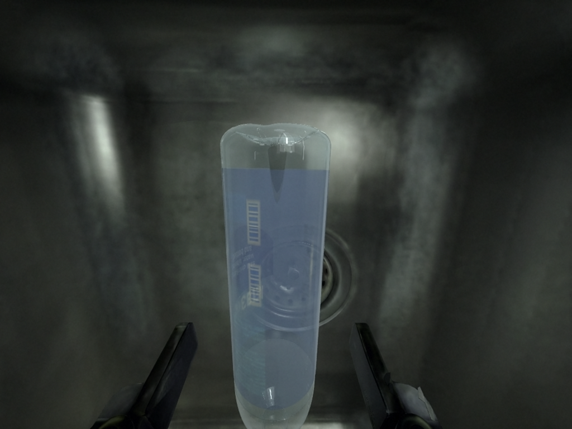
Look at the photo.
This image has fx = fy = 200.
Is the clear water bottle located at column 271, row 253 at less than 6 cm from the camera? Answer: no
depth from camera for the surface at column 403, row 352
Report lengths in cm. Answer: 19.6 cm
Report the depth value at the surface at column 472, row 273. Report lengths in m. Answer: 0.131 m
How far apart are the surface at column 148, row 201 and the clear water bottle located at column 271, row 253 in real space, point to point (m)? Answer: 0.131 m
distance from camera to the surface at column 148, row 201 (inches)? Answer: 6.8 in
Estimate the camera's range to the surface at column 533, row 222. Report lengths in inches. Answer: 3.9 in
